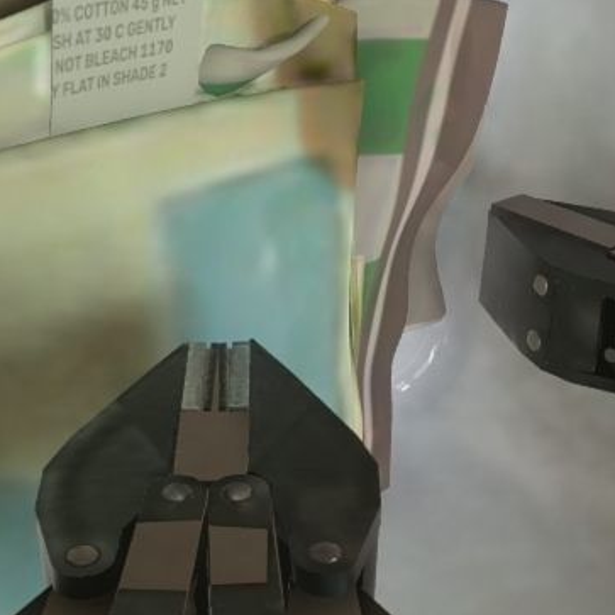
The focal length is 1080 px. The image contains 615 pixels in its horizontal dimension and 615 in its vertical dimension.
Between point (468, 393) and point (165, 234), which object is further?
point (468, 393)

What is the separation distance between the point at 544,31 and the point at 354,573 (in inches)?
8.57

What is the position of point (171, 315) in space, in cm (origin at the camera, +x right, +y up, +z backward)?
(-2.6, -0.2, -20.3)

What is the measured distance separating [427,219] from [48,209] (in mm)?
115

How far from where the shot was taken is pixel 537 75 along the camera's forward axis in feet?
1.022

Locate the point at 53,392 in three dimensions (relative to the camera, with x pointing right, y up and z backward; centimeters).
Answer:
(-4.6, -1.5, -19.5)

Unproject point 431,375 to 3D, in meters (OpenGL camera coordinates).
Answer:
(0.041, -0.023, -0.364)

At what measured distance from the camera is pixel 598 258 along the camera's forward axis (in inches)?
9.69

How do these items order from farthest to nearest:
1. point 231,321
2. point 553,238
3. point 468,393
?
point 468,393 → point 553,238 → point 231,321

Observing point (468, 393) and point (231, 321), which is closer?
point (231, 321)

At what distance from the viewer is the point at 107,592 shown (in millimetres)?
128

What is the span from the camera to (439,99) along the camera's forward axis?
231 mm

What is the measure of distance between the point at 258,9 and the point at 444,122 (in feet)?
0.184

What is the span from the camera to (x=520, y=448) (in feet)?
1.115

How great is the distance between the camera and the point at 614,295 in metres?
0.234

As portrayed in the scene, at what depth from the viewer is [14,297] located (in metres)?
0.183

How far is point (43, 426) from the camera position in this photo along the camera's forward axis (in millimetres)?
196

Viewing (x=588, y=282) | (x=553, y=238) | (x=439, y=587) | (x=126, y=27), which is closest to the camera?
(x=126, y=27)

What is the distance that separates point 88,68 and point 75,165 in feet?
0.054

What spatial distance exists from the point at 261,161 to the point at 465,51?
56mm

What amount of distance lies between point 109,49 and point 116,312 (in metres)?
0.047

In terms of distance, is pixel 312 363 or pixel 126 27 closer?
pixel 126 27

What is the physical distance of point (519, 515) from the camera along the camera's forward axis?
1.057 feet
